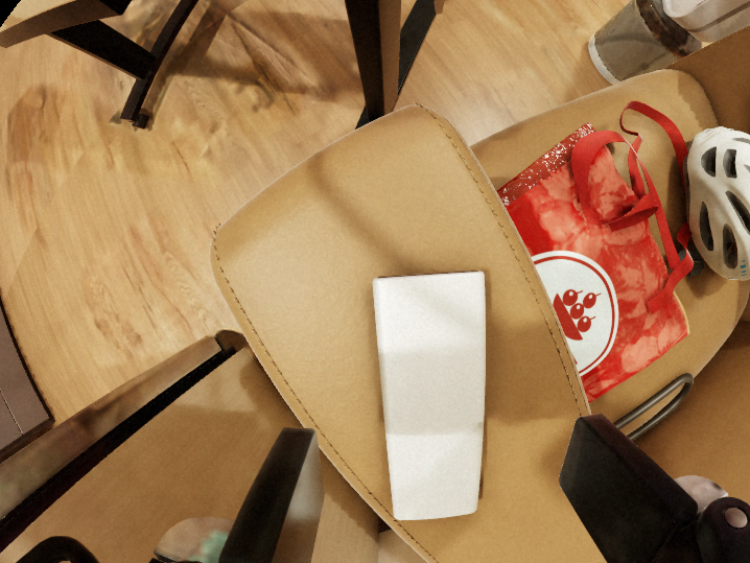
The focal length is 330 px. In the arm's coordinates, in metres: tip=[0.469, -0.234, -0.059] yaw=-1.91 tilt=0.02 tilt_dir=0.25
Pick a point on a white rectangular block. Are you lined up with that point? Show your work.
White rectangular block: pixel (442, 392)
Where the gripper would land: (436, 401)
Offset right in the picture ≈ 0.002 m
Offset up in the picture ≈ 0.003 m
Picture right, in the arm's axes = (cos(yaw), sin(yaw)) = (cos(-1.91), sin(-1.91)) = (-0.333, -0.943)
Picture up, in the arm's axes = (-sin(yaw), cos(yaw)) = (0.943, -0.333)
Move = offset right * picture right + offset up * picture up = 0.002 * (-0.333, -0.943) + 0.003 * (0.943, -0.333) = (0.002, -0.003) m
Target = tip + move = (0.469, -0.234) + (0.002, -0.003) = (0.471, -0.237) m
Length of the move = sqrt(0.002^2 + (-0.003)^2) = 0.004 m
Lined up (within 0.02 m)? 0.004 < 0.02, so yes
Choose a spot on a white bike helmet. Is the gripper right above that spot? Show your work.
White bike helmet: pixel (737, 194)
Where the gripper would land: (436, 401)
Offset right in the picture ≈ 0.384 m
Offset up in the picture ≈ 0.126 m
Picture right, in the arm's axes = (cos(yaw), sin(yaw)) = (cos(-1.91), sin(-1.91)) = (-0.333, -0.943)
Picture up, in the arm's axes = (-sin(yaw), cos(yaw)) = (0.943, -0.333)
Move = offset right * picture right + offset up * picture up = 0.384 * (-0.333, -0.943) + 0.126 * (0.943, -0.333) = (-0.009, -0.404) m
Target = tip + move = (0.469, -0.234) + (-0.009, -0.404) = (0.460, -0.638) m
Length of the move = sqrt((-0.009)^2 + (-0.404)^2) = 0.404 m
Lined up (within 0.02 m)? 0.404 >= 0.02, so no
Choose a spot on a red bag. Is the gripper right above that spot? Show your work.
Red bag: pixel (602, 256)
Where the gripper would land: (436, 401)
Offset right in the picture ≈ 0.207 m
Offset up in the picture ≈ 0.039 m
Picture right, in the arm's axes = (cos(yaw), sin(yaw)) = (cos(-1.91), sin(-1.91)) = (-0.333, -0.943)
Picture up, in the arm's axes = (-sin(yaw), cos(yaw)) = (0.943, -0.333)
Move = offset right * picture right + offset up * picture up = 0.207 * (-0.333, -0.943) + 0.039 * (0.943, -0.333) = (-0.032, -0.208) m
Target = tip + move = (0.469, -0.234) + (-0.032, -0.208) = (0.437, -0.442) m
Length of the move = sqrt((-0.032)^2 + (-0.208)^2) = 0.210 m
Lined up (within 0.02 m)? 0.210 >= 0.02, so no
